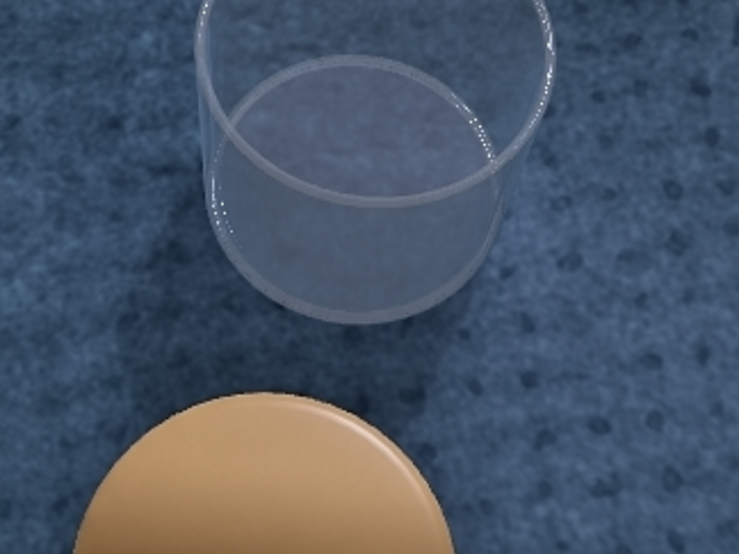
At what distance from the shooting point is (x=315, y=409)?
15.2 centimetres

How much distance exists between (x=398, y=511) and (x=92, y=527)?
1.22 inches

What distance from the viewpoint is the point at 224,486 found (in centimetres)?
14.8

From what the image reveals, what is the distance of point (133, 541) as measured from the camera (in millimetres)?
146

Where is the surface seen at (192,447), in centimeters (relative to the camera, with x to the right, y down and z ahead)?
(-1.8, 1.8, 15.0)

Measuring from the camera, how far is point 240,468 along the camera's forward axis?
14.9 centimetres

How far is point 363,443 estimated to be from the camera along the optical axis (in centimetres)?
15.1

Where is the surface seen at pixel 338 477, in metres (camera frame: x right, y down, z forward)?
(-0.003, 0.020, 0.150)

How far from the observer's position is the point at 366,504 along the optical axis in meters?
0.149

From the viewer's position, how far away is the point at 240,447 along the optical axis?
0.150m

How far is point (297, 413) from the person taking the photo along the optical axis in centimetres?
15.2
